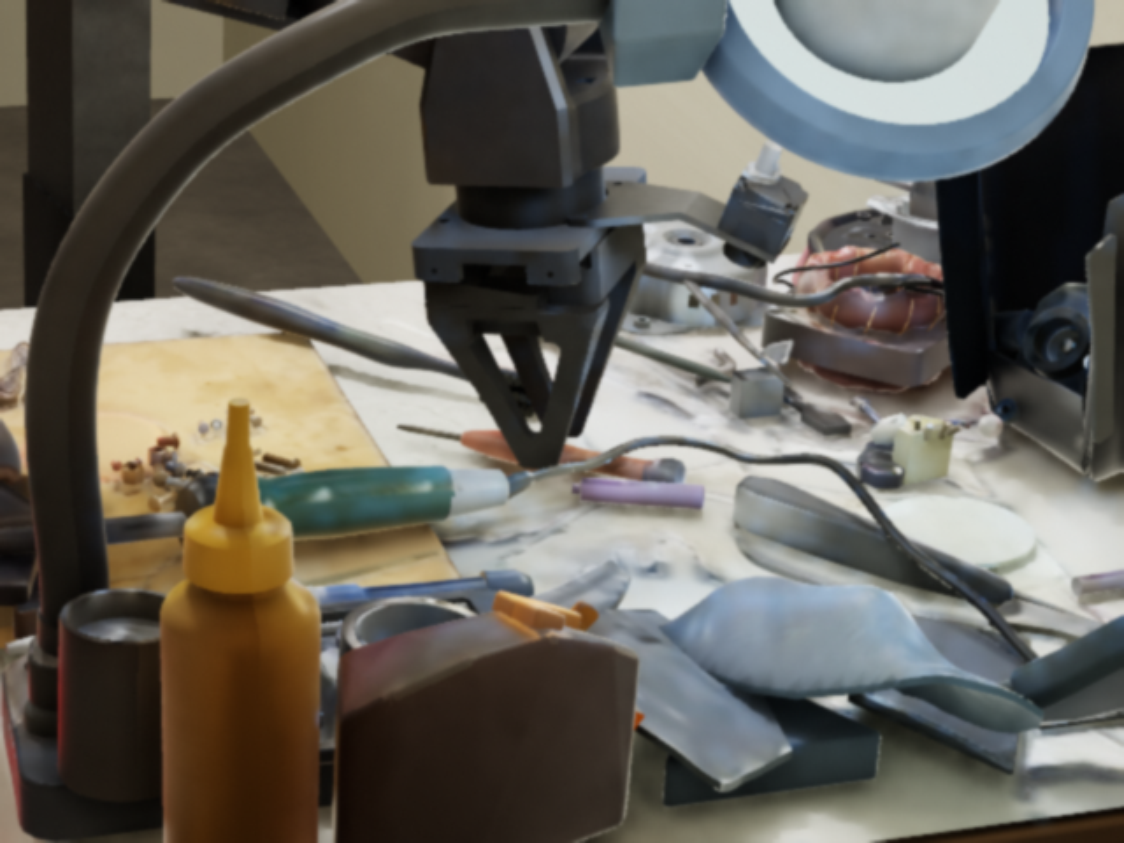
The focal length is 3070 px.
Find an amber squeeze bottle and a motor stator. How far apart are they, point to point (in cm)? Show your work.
Amber squeeze bottle: at (253, 792), depth: about 87.9 cm
Motor stator: at (856, 336), depth: about 128.6 cm
Offset in the image plane: about 25.5 cm
Depth offset = 128.6 - 87.9 = 40.7 cm
Distance = sqrt(offset in the image plane^2 + depth offset^2) = sqrt(25.5^2 + 40.7^2) = 48.0 cm
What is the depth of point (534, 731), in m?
0.915
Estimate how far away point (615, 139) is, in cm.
114.9
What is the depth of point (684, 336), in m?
1.349
